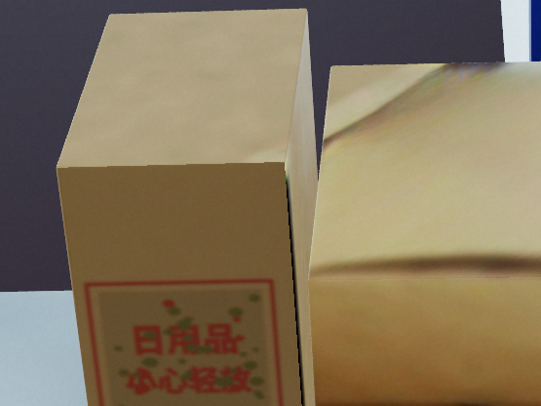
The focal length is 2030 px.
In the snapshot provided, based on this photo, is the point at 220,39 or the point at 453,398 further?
the point at 220,39

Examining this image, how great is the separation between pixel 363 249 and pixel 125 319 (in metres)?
0.154

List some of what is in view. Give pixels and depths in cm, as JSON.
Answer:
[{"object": "cardboard box", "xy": [421, 182], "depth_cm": 74.4}]

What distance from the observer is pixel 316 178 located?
3.097 feet

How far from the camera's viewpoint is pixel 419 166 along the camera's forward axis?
755mm

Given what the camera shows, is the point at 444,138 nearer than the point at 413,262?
No

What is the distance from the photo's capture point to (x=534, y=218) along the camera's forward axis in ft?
2.349

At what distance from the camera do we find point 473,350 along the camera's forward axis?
0.697 meters

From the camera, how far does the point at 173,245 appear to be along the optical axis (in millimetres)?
806

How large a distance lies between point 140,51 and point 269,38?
0.184 feet

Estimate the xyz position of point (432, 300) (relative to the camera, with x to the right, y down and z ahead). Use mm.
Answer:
(55, 33, 688)

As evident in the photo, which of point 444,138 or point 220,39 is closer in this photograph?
point 444,138

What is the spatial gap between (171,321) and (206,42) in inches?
5.29

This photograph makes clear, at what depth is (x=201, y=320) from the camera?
2.696 ft

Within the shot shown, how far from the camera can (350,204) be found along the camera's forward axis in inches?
28.86

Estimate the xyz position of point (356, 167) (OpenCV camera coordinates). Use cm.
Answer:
(3.2, -1.3, 75.8)

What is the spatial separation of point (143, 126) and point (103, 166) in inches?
1.38

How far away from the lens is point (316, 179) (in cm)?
94.4
